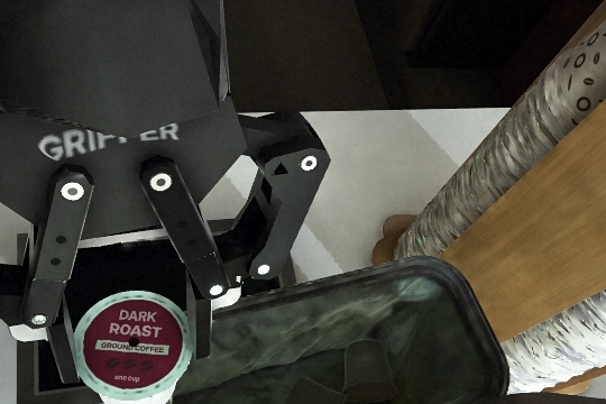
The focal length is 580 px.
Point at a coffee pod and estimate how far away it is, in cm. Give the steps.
Position in the image: (147, 327)
Endpoints: (93, 390), (177, 306)
Size in pixels = √((177 - 93)² + (390 - 306)²) = 119 px
Actual size ≈ 5.0 cm
Depth = focal length · actual size / size in pixels = 580 · 5.0 / 119 = 24.4 cm
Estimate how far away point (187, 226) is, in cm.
18.6
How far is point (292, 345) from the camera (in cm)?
49.8
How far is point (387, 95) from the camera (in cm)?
200.2
